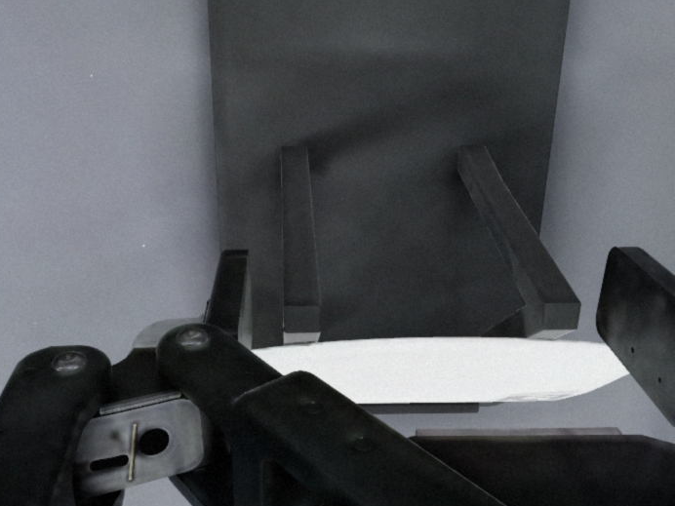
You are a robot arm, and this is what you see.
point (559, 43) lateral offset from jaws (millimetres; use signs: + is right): +47
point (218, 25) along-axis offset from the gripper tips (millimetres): 54
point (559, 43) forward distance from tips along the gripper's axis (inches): 2.1
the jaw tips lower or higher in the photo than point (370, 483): higher
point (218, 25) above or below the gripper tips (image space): above
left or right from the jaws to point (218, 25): left
